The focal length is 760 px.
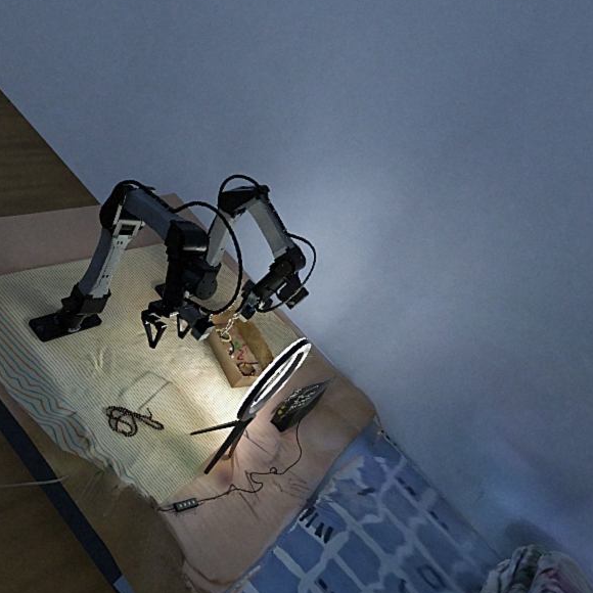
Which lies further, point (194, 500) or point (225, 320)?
point (225, 320)

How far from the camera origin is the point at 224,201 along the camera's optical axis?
2.197 m

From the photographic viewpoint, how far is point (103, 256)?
188.5 cm

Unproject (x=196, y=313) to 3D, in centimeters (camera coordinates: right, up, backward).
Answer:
(-22.3, -3.7, -171.5)

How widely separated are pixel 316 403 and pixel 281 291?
0.384 metres

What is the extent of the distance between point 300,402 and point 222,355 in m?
0.269

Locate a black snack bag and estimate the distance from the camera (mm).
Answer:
[283, 414], 2246 mm

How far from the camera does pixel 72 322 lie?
2003mm

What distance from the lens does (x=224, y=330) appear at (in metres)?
2.395

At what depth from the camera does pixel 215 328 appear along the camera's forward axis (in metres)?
2.292

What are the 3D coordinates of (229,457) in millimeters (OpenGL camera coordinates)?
(-180, -432, -2069)

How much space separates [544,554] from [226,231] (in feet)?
4.315

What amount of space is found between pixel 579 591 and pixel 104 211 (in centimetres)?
162.1

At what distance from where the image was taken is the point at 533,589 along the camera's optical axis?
6.783 ft

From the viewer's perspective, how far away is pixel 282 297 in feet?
7.289

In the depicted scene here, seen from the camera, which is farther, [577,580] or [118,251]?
[577,580]

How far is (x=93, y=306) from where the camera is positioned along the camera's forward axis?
195.6 cm

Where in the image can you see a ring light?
(260, 384)

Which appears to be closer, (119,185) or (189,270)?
(189,270)
